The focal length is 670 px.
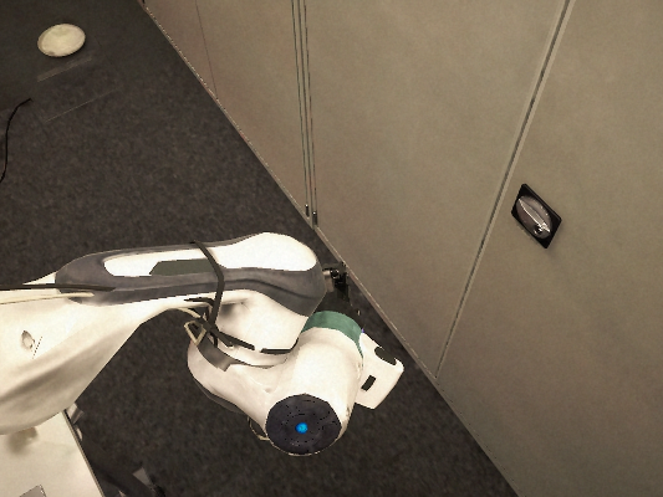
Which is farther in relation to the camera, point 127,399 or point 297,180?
point 297,180

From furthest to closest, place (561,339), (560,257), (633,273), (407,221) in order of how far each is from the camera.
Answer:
(407,221) > (561,339) > (560,257) > (633,273)

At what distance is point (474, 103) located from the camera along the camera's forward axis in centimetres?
106.1

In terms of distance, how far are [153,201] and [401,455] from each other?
46.50 inches

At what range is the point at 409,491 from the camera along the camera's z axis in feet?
5.917

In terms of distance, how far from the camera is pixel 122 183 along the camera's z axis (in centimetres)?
234.4

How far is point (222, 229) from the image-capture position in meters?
2.241

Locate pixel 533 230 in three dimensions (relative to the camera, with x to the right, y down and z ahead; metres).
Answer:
(0.322, -0.029, 1.063)

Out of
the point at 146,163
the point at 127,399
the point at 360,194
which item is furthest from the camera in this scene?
the point at 146,163

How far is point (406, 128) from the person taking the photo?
130.6cm

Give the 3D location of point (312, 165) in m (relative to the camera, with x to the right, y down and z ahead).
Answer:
(-0.053, -0.238, 1.917)

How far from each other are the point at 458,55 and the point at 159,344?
1.365 meters

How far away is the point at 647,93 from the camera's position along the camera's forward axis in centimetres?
75.4

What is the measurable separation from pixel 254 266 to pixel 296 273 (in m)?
0.041

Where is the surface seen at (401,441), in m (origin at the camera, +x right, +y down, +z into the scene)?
(0.196, 0.544, 1.872)

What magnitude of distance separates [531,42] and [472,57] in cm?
14.0

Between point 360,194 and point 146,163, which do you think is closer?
point 360,194

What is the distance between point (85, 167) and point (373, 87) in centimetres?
141.9

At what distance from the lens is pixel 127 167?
2.380m

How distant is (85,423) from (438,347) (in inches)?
40.39

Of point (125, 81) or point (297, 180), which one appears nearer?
point (297, 180)

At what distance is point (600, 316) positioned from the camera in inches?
41.40

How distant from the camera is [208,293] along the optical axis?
571 mm
